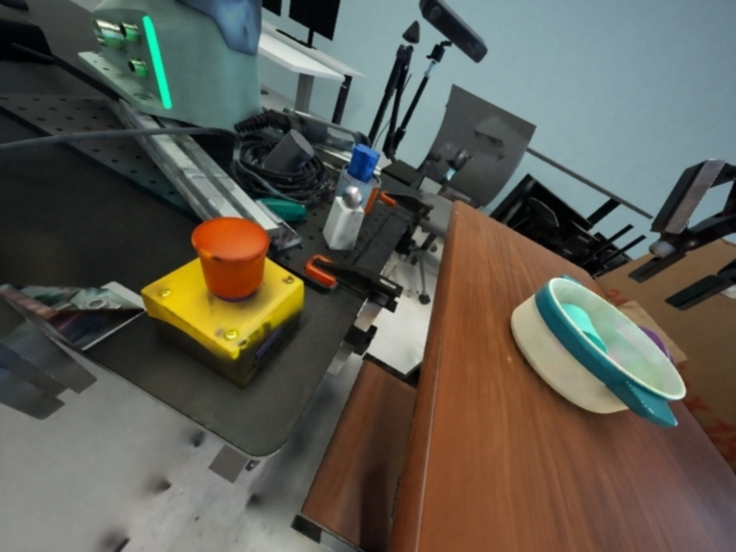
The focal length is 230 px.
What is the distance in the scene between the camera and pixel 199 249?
115 millimetres

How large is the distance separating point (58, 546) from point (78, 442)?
0.195m

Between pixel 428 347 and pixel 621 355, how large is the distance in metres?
0.223

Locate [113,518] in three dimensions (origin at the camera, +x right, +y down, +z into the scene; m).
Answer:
(-0.578, 0.552, 0.518)

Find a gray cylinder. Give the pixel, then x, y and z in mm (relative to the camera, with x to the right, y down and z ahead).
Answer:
(287,162), at (-115, -161, 324)

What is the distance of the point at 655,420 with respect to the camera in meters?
0.162

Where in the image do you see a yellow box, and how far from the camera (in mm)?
[237, 288], 137 mm

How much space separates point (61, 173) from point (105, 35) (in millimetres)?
161

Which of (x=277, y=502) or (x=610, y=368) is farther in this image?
(x=277, y=502)

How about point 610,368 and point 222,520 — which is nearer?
point 610,368

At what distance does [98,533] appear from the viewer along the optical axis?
0.499 meters

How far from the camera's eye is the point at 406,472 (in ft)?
0.448

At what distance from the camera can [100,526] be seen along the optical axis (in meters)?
0.505

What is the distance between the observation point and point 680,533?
6.51 inches

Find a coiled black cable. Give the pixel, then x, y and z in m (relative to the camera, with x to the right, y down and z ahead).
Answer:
(254,149), at (-0.165, -0.184, 0.331)

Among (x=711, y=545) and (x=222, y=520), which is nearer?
(x=711, y=545)

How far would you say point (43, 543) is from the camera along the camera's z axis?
46.9 cm

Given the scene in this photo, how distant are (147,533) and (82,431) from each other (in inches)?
11.91

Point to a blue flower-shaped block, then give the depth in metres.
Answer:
[364, 156], 0.329 metres

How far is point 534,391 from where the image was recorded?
20.6 centimetres

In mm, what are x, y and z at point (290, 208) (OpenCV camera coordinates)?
(-96, -84, 283)
